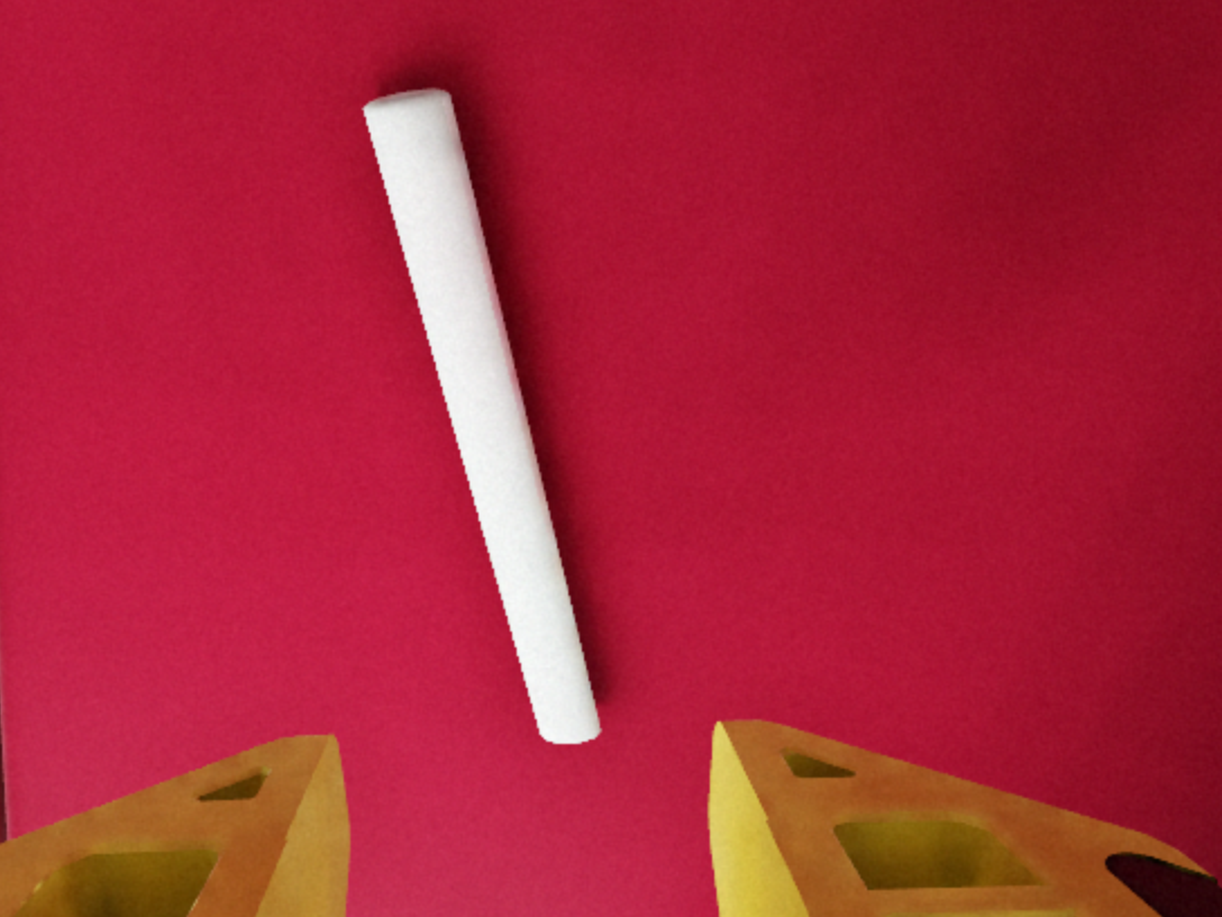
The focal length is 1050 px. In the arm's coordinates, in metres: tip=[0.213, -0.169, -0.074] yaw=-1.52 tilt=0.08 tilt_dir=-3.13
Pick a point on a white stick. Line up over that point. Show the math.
White stick: pixel (484, 353)
Spot straight below the gripper: (523, 581)
Offset right in the image ~ -0.004 m
Offset up in the image ~ 0.029 m
Image right, in the arm's axes = (cos(yaw), sin(yaw)) = (cos(-1.52), sin(-1.52)) = (0.051, -0.999)
Image up, in the arm's axes = (-sin(yaw), cos(yaw)) = (0.999, 0.051)
Move = offset right * image right + offset up * image up = -0.004 * (0.051, -0.999) + 0.029 * (0.999, 0.051) = (0.029, 0.005) m
Goal = tip + move = (0.213, -0.169) + (0.029, 0.005) = (0.242, -0.164) m
Length of the move = sqrt(0.029**2 + 0.005**2) = 0.029 m
Lined up already (within 0.02 m)? 0.029 >= 0.02, so no
